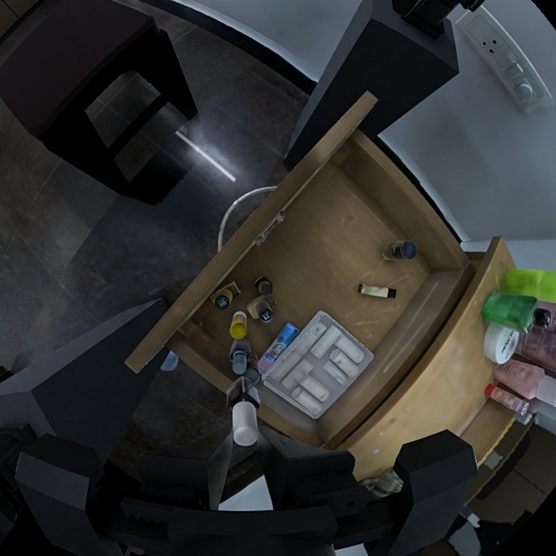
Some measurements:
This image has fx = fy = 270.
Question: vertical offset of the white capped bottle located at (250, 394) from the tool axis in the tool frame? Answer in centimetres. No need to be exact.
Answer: Up 1 centimetre

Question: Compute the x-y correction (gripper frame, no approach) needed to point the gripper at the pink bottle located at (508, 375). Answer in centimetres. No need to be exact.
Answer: Right 33 centimetres; down 3 centimetres

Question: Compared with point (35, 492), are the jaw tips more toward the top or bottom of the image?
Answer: Top

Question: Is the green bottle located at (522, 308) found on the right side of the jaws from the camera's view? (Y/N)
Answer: Y

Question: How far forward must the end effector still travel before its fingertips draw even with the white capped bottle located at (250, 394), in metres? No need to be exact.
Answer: 0.04 metres

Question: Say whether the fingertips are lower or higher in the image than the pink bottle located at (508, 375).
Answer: Lower

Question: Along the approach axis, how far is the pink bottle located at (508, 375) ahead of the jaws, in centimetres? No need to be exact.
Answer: 5 centimetres

